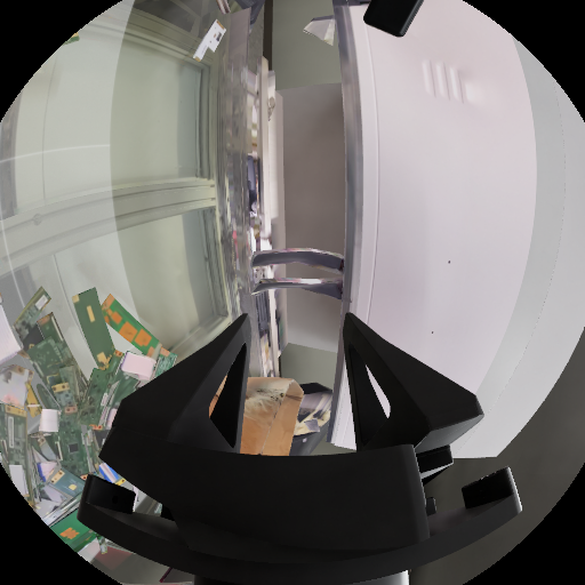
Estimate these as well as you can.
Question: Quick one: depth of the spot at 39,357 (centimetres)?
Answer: 13.9 centimetres

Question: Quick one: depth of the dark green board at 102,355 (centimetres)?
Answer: 22.7 centimetres

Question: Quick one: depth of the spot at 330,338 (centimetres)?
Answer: 112.9 centimetres

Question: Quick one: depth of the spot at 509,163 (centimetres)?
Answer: 22.8 centimetres

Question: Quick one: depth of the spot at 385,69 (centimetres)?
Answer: 24.1 centimetres

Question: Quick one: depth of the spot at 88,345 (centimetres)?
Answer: 20.7 centimetres

